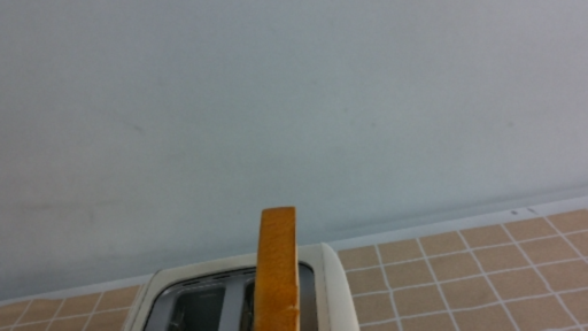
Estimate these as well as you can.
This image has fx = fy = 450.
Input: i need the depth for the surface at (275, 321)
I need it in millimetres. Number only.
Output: 161
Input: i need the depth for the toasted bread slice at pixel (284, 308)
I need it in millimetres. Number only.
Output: 166
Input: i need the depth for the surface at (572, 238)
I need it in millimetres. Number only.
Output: 464
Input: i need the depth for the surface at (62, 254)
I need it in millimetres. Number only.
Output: 547
